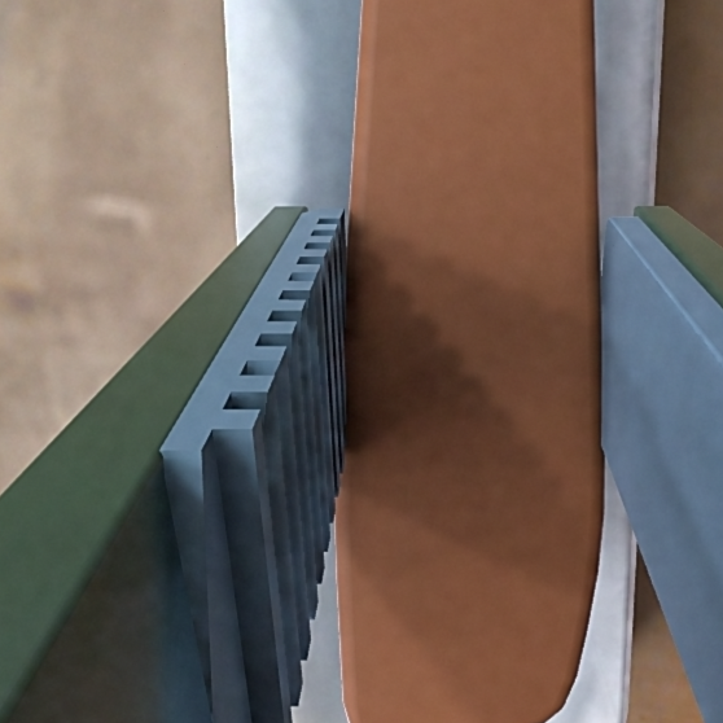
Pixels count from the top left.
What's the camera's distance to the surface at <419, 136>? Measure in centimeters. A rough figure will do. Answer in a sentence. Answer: The camera is separated from the surface at <419, 136> by 8 cm.
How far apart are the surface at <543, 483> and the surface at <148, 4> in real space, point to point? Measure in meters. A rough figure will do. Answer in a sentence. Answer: Going straight from the surface at <543, 483> to the surface at <148, 4> covers 0.11 m.
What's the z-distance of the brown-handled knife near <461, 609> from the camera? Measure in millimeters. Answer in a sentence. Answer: In camera coordinates, the brown-handled knife near <461, 609> has a depth of 83 mm.
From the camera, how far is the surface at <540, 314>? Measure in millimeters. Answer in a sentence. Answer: The camera sees the surface at <540, 314> at a depth of 77 mm.
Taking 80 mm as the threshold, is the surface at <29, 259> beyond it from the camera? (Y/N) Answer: Y
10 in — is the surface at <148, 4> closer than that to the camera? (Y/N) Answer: Y
